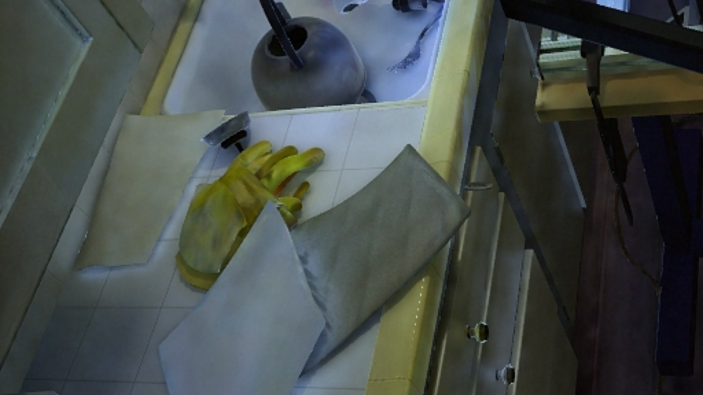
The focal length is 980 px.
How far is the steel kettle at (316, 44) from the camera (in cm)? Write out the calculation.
True span ≈ 16.7 cm
Endpoints: (254, 50), (351, 42)
Apparent span = sqrt((351 - 254)^2 + (50 - 42)^2) = 97 px
Depth = focal length * true span / apparent span = 980 * 16.7 / 97 = 168.7 cm
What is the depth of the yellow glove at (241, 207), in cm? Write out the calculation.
True span ≈ 25.1 cm
Endpoints: (175, 257), (321, 149)
Apparent span = sqrt((321 - 175)^2 + (257 - 149)^2) = 182 px
Depth = focal length * true span / apparent span = 980 * 25.1 / 182 = 135.2 cm
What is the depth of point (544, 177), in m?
1.860
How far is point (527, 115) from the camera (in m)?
1.762
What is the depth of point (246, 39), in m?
1.833
